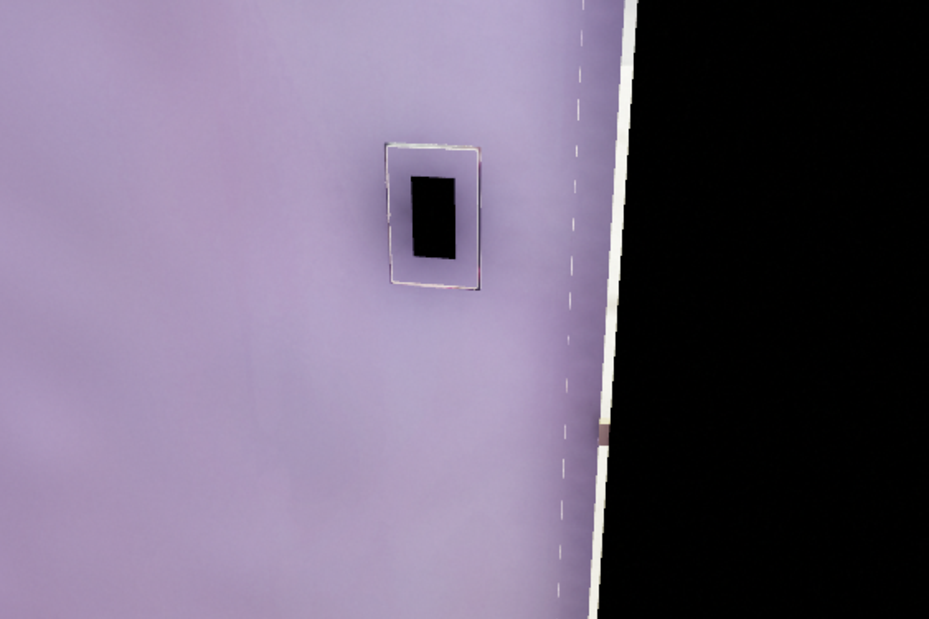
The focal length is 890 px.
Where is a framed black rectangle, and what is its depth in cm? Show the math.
Pixel: (429, 243)
Opposite edges: (433, 176), (433, 257)
Span in pixels = 257 − 176 = 81 px
Real span ≈ 7.0 cm
Distance from the camera = focal length × real span ÷ span in pixels = 890 × 7.0 ÷ 81 = 76.9 cm
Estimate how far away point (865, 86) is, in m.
0.580
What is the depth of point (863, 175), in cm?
60.1
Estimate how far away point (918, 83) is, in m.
0.572
